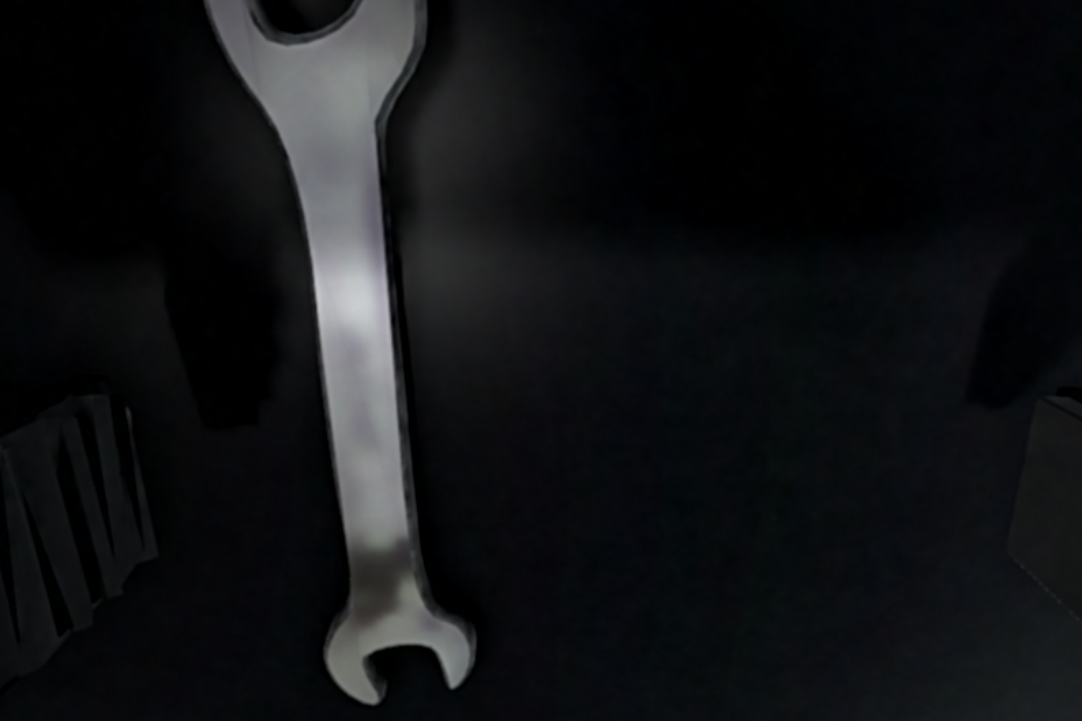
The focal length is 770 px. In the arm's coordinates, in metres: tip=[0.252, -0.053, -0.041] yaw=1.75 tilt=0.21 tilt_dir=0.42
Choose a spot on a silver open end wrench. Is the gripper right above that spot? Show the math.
Silver open end wrench: at (383, 38)
Spot straight below the gripper: (581, 379)
Error right in the image ≈ -0.021 m
Error up in the image ≈ 0.041 m
Image right, in the arm's axes = (cos(yaw), sin(yaw)) = (cos(1.75), sin(1.75)) = (-0.178, 0.984)
Image up, in the arm's axes = (-sin(yaw), cos(yaw)) = (-0.984, -0.178)
Move = error right * image right + error up * image up = -0.021 * (-0.178, 0.984) + 0.041 * (-0.984, -0.178) = (-0.037, -0.028) m
Goal = tip + move = (0.252, -0.053) + (-0.037, -0.028) = (0.215, -0.081) m
Length of the move = sqrt((-0.037)^2 + (-0.028)^2) = 0.046 m
Lined up (within 0.02 m)? 0.046 >= 0.02, so no
